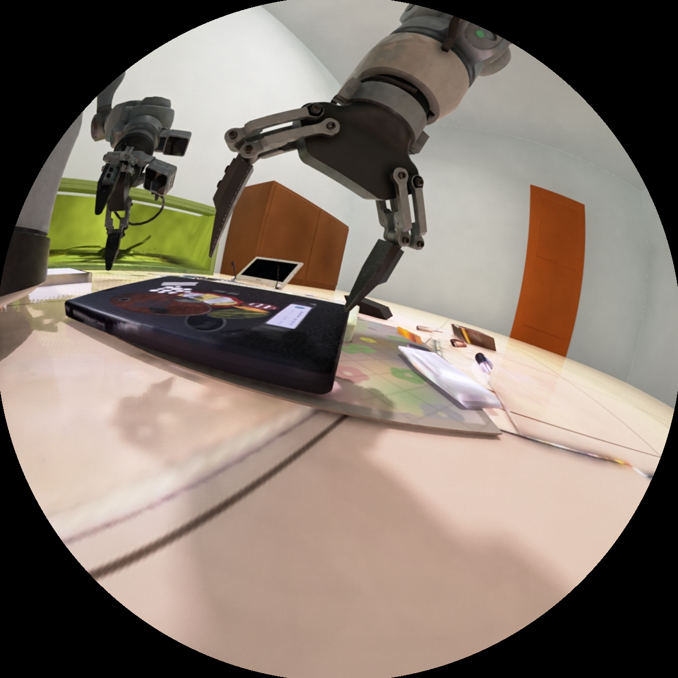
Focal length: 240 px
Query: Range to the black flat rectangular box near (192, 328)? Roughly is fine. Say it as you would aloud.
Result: fourteen centimetres
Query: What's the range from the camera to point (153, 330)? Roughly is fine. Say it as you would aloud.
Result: twelve centimetres
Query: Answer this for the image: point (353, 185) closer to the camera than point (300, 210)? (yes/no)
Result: yes
